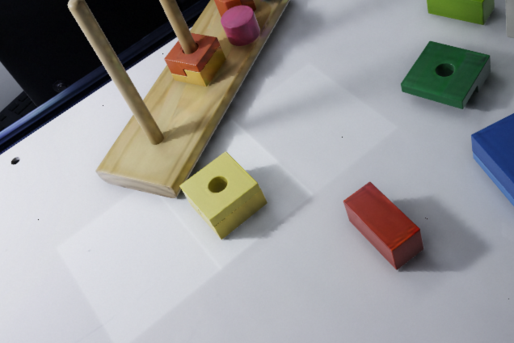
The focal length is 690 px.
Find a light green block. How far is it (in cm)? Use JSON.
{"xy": [469, 2], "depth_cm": 65.9}
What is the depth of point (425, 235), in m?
0.53
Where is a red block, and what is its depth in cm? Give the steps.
Pixel: (369, 218)
Opposite edges: (354, 193), (414, 256)
Apparent size = sqrt((414 - 354)^2 + (256 - 193)^2) = 87 px
Physical size: about 6.6 cm
Distance = focal length * physical size / apparent size = 690 * 6.6 / 87 = 52.3 cm
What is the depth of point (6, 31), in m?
0.84
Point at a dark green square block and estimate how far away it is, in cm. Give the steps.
Pixel: (450, 69)
Opposite edges: (413, 64), (483, 84)
Apparent size = sqrt((483 - 413)^2 + (84 - 64)^2) = 73 px
Physical size: about 6.4 cm
Distance = focal length * physical size / apparent size = 690 * 6.4 / 73 = 60.5 cm
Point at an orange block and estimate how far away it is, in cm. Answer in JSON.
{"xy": [175, 56], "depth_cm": 67.3}
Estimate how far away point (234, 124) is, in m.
0.66
